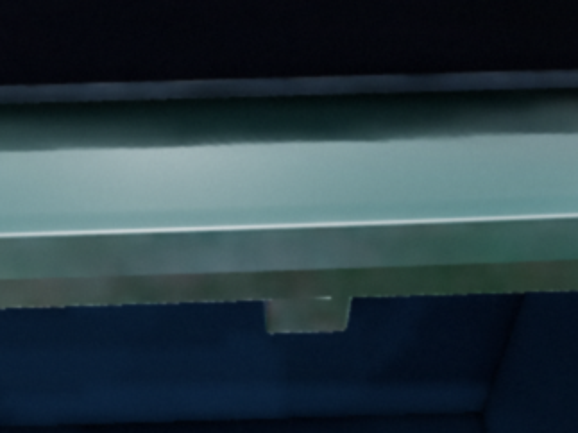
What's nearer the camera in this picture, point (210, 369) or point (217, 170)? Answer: point (217, 170)
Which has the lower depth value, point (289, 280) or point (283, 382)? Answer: point (289, 280)
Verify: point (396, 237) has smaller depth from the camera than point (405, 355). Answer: yep
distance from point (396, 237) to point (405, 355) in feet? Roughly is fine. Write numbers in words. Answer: two feet
